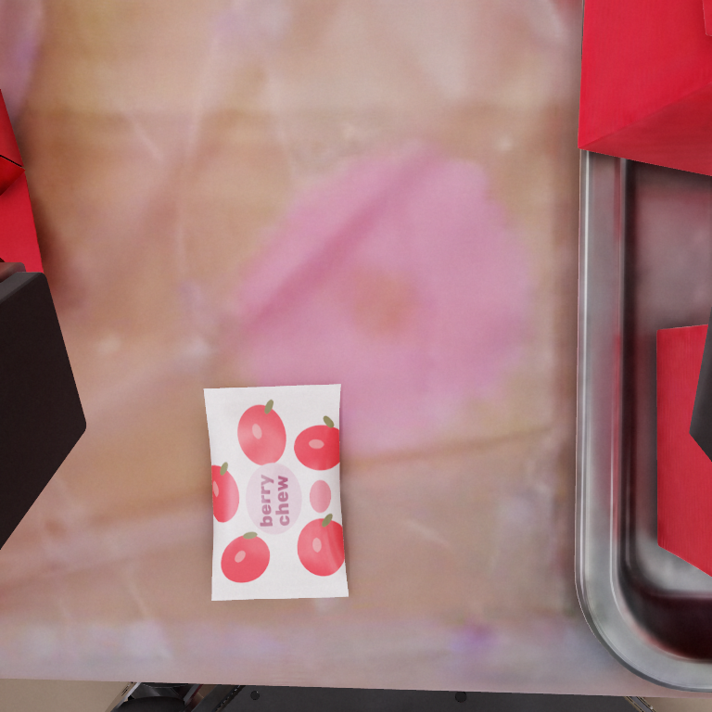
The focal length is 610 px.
Measured from the camera, the white packet near (285, 558) is 18.8 cm away.
In this image, the depth of pixel (361, 562) is roughly 19.3 cm.
In the real scene, the white packet near (285, 558) and pixel (477, 421) are separated by 7.4 cm, point to point.
The z-distance from the camera to pixel (522, 186) is 19.2 cm.
From where the picture was taken, pixel (525, 387) is about 19.2 cm away.
The depth at pixel (654, 417) is 19.0 cm.
As far as I can tell, pixel (251, 58) is 19.3 cm from the camera.
